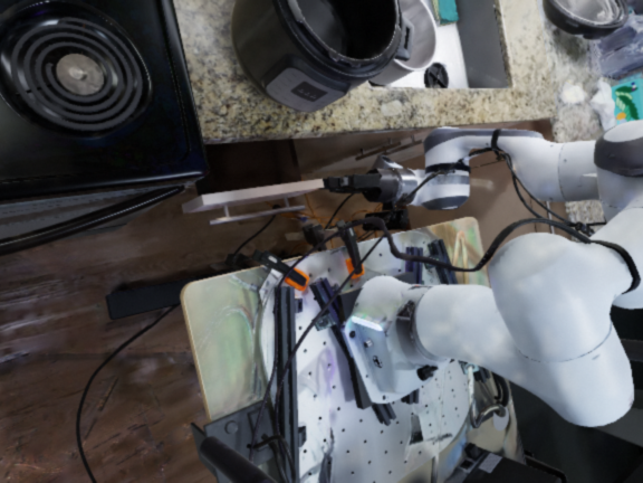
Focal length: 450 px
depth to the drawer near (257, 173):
93.2 centimeters
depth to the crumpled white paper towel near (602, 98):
144.7 centimeters
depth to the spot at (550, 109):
130.4 centimeters
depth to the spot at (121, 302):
136.4 centimeters
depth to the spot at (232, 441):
69.7 centimeters
